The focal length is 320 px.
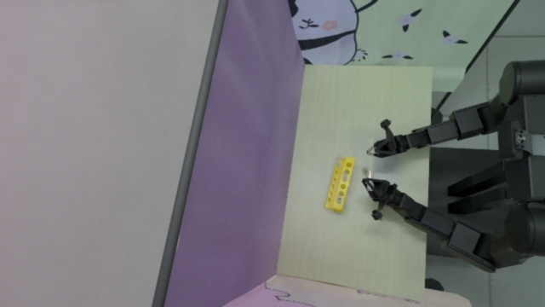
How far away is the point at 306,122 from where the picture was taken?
1.547 metres

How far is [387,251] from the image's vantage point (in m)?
1.328

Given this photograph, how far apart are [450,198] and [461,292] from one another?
0.581 meters

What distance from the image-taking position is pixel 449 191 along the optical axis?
68.70 inches

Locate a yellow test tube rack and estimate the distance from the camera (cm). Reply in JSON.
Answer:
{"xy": [332, 194], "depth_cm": 142.0}

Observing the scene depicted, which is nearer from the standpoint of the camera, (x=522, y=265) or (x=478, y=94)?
(x=522, y=265)

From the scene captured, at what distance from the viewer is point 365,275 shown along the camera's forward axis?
4.342 ft

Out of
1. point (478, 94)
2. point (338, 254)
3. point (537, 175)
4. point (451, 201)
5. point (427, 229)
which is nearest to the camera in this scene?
point (537, 175)

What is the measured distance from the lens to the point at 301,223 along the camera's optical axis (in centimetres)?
143.2

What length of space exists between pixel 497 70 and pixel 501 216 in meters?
1.033

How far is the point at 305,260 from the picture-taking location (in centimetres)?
138.9

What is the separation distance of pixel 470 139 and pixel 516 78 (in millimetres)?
1389

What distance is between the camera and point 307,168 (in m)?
1.489

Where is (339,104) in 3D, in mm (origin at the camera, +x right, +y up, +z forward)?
(323, 237, 1535)

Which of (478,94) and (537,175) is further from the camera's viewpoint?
(478,94)

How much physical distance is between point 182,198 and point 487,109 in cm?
115.9

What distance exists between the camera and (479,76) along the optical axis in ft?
7.022

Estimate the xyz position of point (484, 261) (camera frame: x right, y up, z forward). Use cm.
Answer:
(70.3, -35.7, 105.0)
